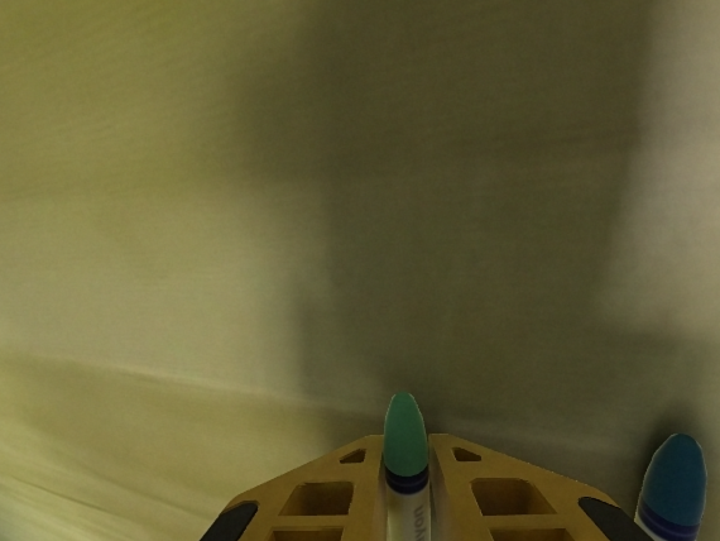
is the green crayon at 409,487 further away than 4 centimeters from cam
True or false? True
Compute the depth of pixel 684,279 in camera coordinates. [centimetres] 6.4 centimeters
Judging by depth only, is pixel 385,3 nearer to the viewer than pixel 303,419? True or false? True
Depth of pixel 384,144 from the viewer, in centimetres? 7.7 centimeters
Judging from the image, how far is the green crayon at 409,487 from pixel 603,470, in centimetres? 4.7 centimeters
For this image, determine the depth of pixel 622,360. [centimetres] 7.3 centimeters
